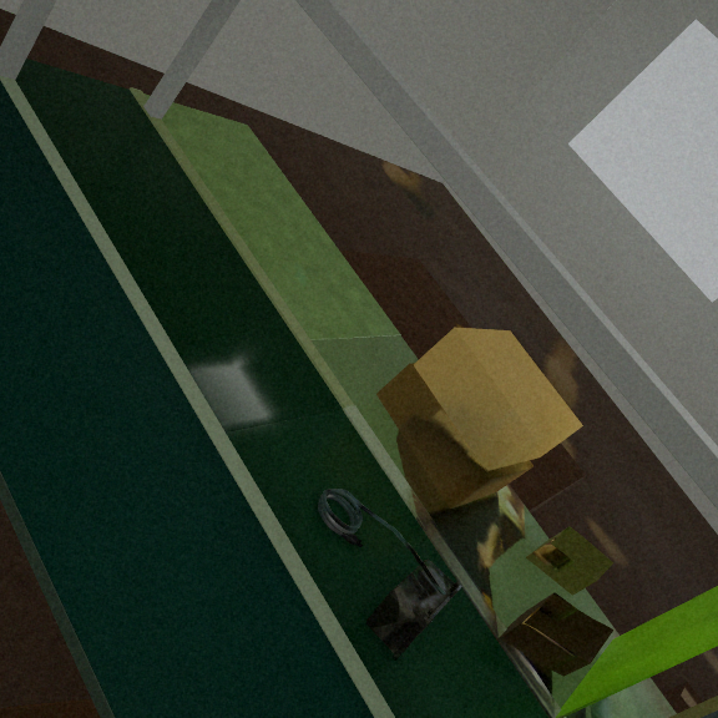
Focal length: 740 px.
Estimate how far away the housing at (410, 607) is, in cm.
118.4
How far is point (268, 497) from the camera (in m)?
1.343
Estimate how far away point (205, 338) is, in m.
1.533
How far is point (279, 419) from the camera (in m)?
1.519
